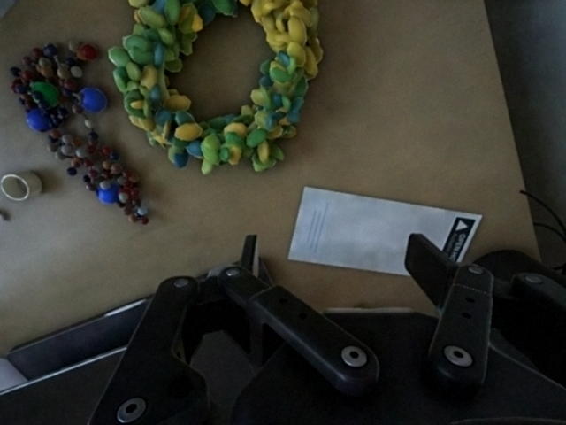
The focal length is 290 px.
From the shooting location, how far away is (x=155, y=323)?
85 millimetres

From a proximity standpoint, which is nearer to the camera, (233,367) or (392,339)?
(392,339)

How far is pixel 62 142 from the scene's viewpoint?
27.9 centimetres

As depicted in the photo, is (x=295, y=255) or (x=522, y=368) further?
(x=295, y=255)

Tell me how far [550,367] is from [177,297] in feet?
0.420

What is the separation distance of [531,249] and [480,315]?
1.217ft

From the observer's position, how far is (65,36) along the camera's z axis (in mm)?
259

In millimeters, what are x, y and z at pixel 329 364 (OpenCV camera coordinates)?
(11, 36, 68)

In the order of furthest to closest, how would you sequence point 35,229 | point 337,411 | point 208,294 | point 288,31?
point 35,229 → point 288,31 → point 208,294 → point 337,411

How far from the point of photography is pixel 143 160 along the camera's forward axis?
11.81 inches

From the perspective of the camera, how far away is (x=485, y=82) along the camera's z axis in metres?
0.287

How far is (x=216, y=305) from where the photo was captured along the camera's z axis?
107mm

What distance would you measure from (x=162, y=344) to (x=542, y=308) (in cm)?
13.0

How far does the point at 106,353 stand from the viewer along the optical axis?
0.950 feet

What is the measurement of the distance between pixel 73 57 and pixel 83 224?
0.554 feet

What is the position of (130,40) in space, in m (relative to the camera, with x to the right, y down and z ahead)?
(-0.119, -0.134, 0.225)

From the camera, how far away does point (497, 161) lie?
0.316 meters
